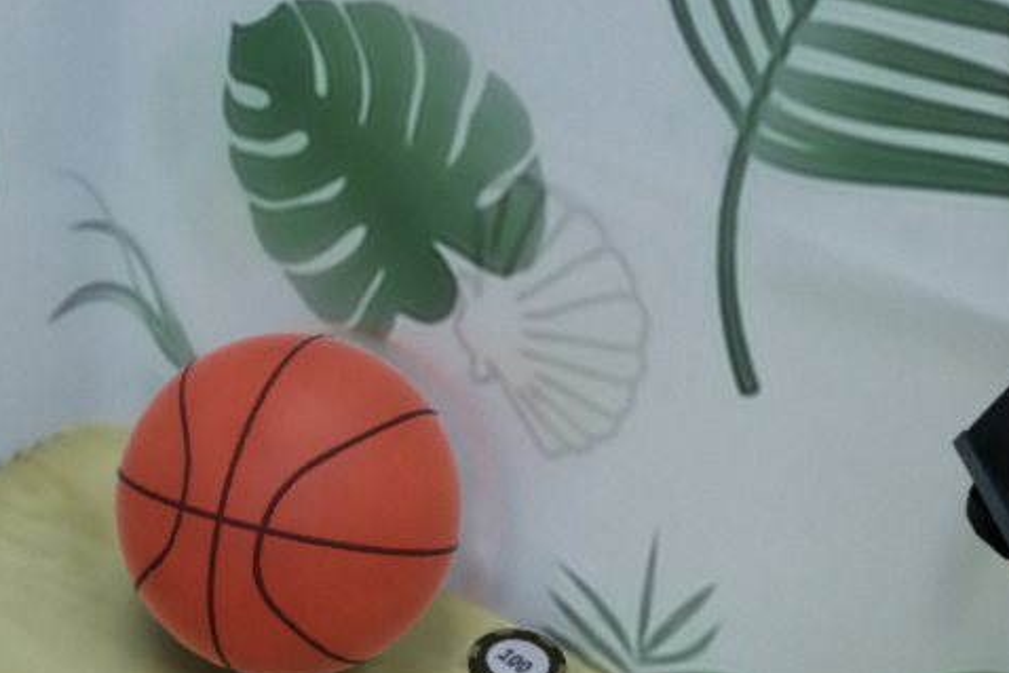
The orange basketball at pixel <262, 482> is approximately 126 mm in width.
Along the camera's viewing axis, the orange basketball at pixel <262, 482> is 584 mm out.
